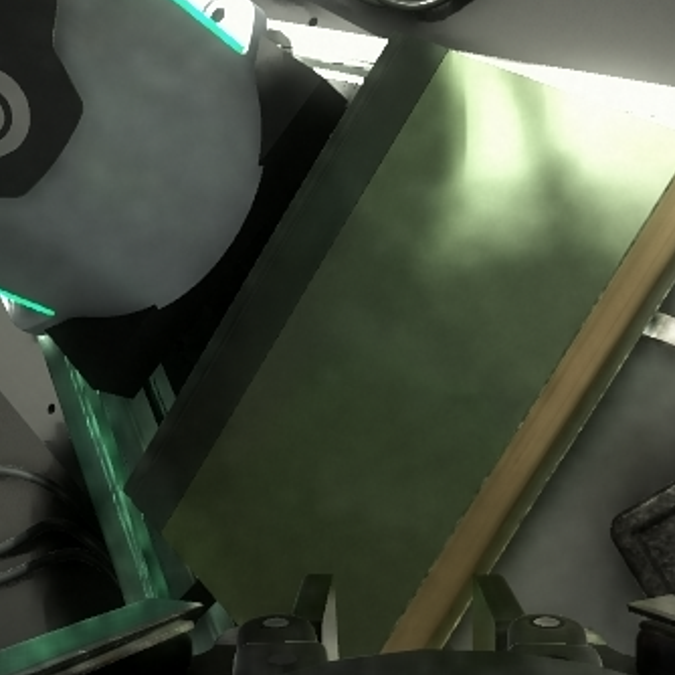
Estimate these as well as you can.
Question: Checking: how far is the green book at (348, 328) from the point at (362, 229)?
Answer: 3.9 cm

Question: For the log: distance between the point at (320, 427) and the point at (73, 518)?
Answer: 22.3 cm

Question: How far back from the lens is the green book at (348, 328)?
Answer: 31.3 cm

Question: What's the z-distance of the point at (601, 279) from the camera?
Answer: 25.9 cm

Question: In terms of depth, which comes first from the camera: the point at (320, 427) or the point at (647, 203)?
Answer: The point at (647, 203)

